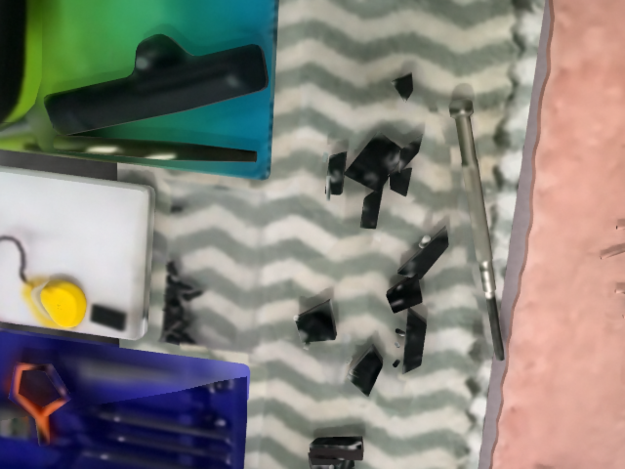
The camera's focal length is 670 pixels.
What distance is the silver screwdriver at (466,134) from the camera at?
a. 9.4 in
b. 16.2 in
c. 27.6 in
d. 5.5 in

a.

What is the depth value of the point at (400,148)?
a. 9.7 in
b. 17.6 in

a.

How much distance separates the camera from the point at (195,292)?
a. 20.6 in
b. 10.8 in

b.

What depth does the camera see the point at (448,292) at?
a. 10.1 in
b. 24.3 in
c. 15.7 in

a.

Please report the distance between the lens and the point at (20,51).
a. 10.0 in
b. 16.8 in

a.

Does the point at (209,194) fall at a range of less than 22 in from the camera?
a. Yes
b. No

a.

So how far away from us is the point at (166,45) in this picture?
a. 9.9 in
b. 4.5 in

a.

